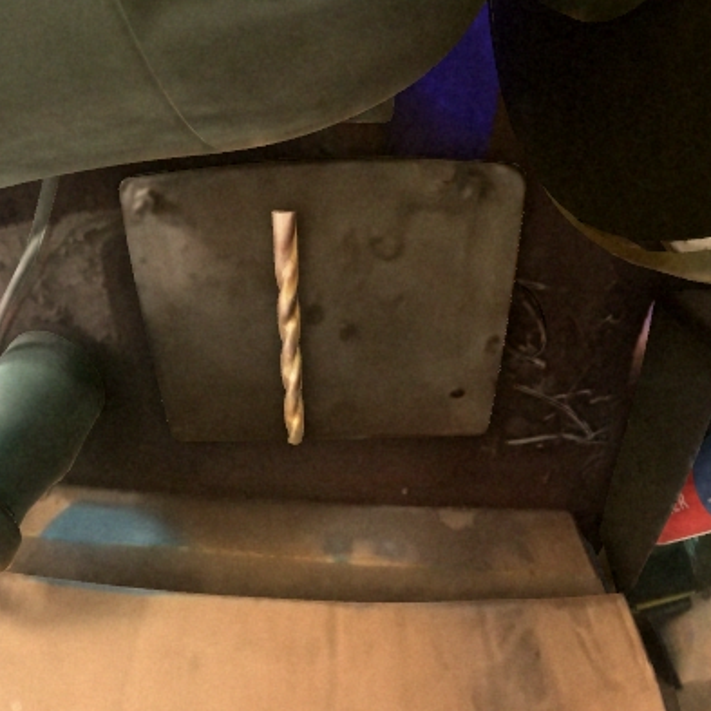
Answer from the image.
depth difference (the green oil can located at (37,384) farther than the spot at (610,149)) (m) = 0.129
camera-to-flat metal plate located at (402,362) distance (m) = 0.256
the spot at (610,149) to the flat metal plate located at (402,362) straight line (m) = 0.179
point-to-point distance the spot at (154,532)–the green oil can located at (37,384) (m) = 0.118
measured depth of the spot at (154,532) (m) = 0.274
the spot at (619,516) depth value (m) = 0.288
